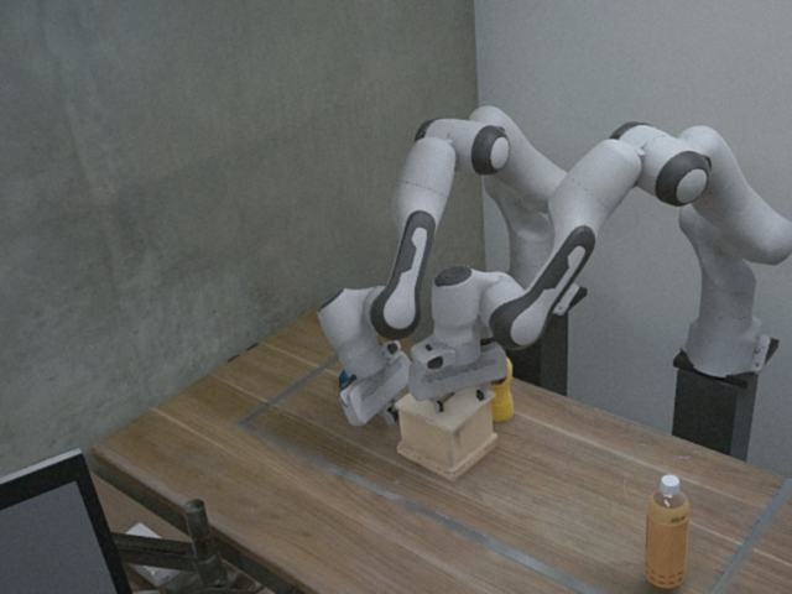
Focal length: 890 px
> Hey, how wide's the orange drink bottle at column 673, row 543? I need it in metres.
0.07 m.
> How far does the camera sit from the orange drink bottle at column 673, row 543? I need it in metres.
1.43 m.
